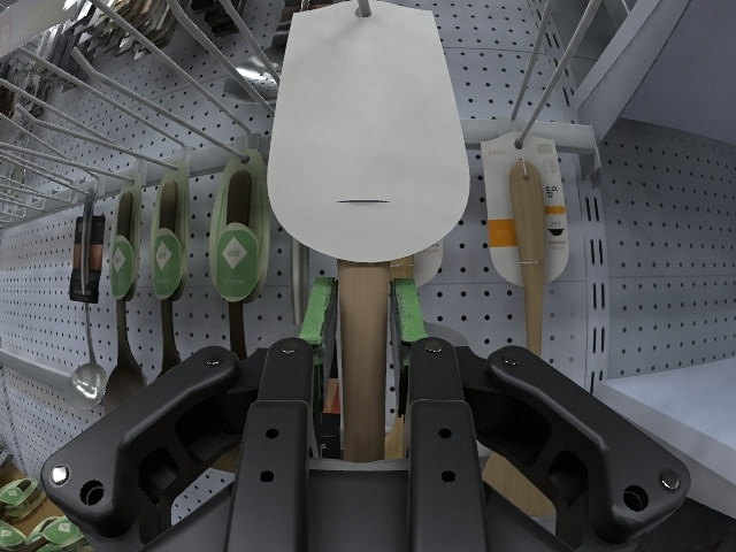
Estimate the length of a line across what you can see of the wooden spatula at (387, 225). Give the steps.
Physical span ≈ 5.8 cm
Edges: (301, 243), (464, 210)
Span in the image = √((464 - 301)² + (243 - 210)²) = 166 px
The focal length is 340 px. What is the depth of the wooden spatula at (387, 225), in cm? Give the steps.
Distance from the camera = focal length × physical span / span in the image = 340 × 5.8 / 166 = 11.9 cm
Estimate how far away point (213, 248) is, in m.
0.33
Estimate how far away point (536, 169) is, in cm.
27.3
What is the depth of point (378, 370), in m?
0.11
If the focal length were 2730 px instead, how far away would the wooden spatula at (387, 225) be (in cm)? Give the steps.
Distance from the camera = focal length × physical span / span in the image = 2730 × 5.8 / 166 = 95.4 cm
